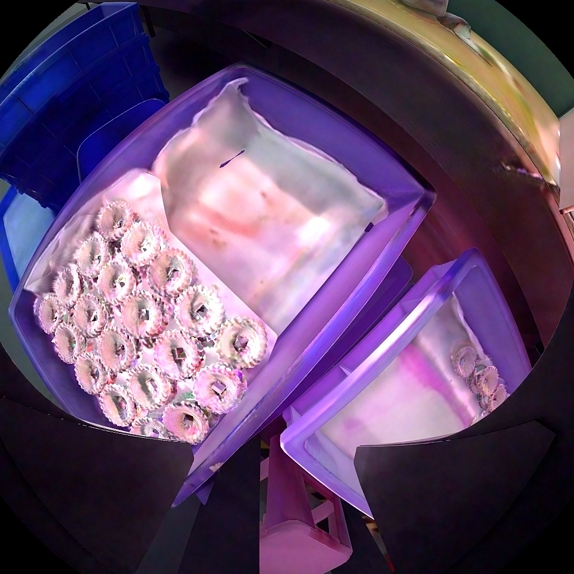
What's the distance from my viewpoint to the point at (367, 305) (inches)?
15.4 inches
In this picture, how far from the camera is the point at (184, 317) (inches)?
10.5 inches
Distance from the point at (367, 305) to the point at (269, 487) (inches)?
21.6 inches
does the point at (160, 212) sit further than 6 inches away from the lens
Yes
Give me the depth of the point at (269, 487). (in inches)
19.7 inches
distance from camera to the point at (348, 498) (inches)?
9.3 inches
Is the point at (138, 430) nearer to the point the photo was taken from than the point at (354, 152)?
Yes
